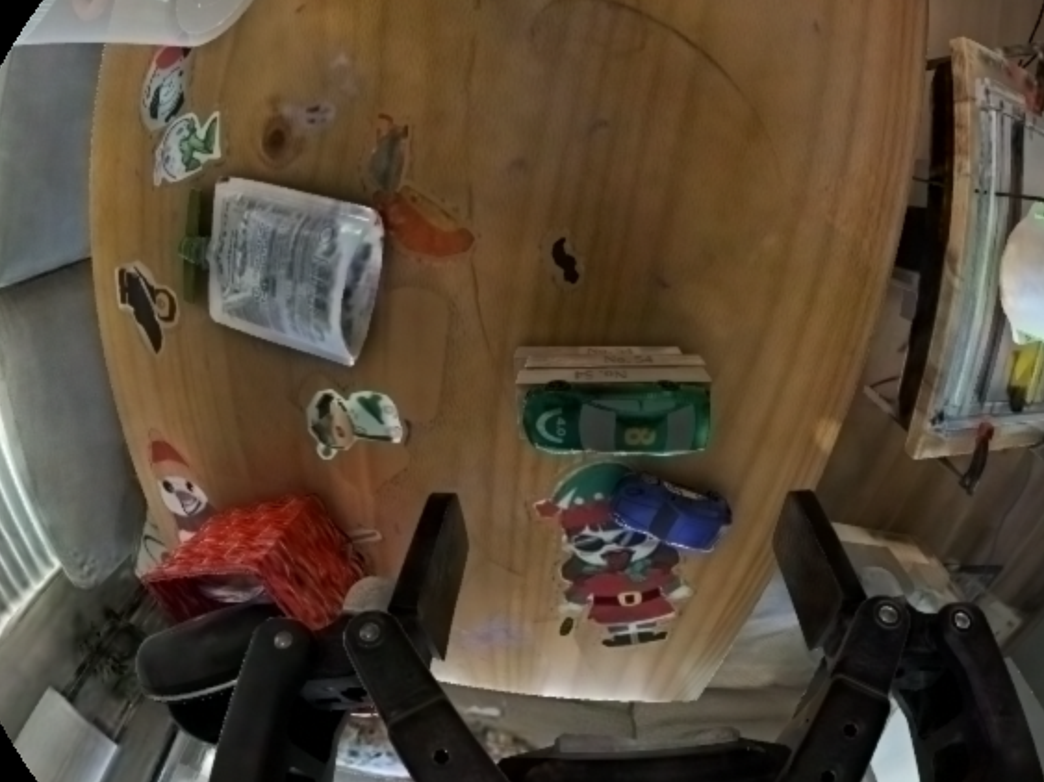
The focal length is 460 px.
the toy car at pixel x=681, y=416 actual length = 6.9 cm
farther from viewpoint the toy car at pixel x=681, y=416 vs the wooden block at pixel x=562, y=360 = the wooden block
the toy car at pixel x=681, y=416 width across = 2.5 cm
measured depth of the blue toy car at pixel x=666, y=501 = 22.9 cm
